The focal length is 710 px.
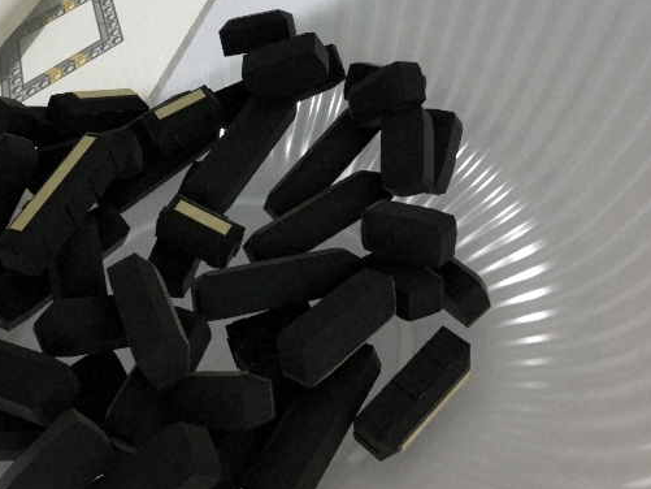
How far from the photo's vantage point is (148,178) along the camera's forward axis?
13.7cm

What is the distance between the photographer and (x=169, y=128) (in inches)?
5.22

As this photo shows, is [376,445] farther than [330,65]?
No

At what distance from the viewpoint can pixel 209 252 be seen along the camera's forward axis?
0.122 m

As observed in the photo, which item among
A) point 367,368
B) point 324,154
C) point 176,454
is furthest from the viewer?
point 324,154

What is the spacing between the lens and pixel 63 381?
97 mm

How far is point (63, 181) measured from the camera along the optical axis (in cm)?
11.4

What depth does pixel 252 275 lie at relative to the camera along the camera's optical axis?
113 millimetres

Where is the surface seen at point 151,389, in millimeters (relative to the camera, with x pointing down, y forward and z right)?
(21, 100, -25)

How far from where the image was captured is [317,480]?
0.104 m

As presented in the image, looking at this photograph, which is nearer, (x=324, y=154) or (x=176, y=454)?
(x=176, y=454)

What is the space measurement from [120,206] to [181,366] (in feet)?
0.166

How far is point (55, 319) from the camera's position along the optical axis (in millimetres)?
102

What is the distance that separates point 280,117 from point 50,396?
0.065 metres

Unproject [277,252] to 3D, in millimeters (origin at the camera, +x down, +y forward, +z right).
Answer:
(1, 121, -8)

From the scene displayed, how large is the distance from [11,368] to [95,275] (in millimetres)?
25
